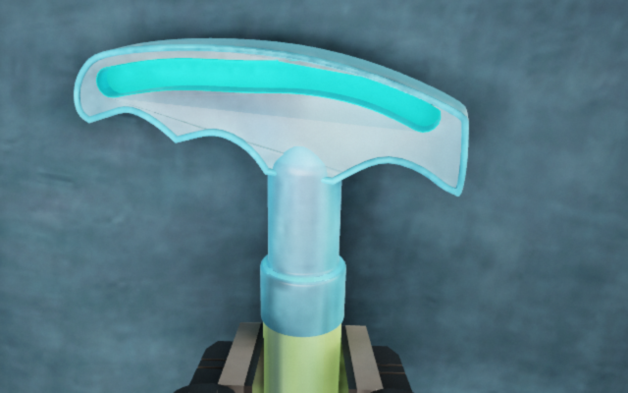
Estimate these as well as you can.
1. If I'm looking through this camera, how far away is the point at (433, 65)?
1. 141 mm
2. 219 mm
1
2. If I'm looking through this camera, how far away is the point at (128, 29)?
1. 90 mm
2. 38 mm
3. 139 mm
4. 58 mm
3
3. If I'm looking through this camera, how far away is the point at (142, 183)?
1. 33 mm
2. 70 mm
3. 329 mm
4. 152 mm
4
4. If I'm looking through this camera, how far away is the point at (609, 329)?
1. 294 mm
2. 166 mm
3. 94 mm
2
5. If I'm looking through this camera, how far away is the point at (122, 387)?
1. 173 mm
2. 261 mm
1
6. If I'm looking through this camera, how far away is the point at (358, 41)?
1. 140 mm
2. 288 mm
1
